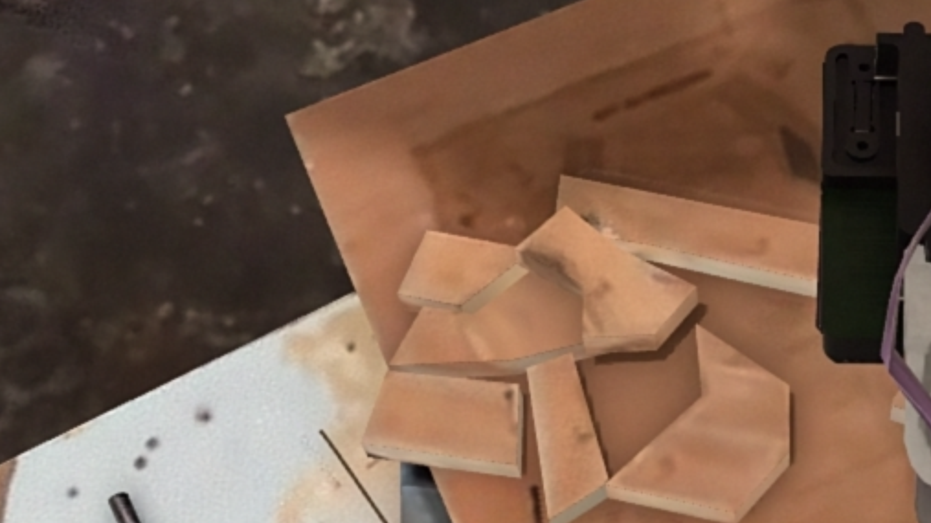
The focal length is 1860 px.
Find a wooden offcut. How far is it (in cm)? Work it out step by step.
Location: (680, 478)
Edges: (676, 511), (760, 365)
Size in the image = √((760 − 676)² + (511 − 365)²) = 168 px
Physical size ≈ 6.1 cm
Distance = focal length × physical size ÷ size in the image = 1860 × 6.1 ÷ 168 = 67.5 cm
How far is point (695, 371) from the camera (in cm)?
67.8
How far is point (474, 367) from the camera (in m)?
0.672
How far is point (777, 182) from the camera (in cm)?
70.7
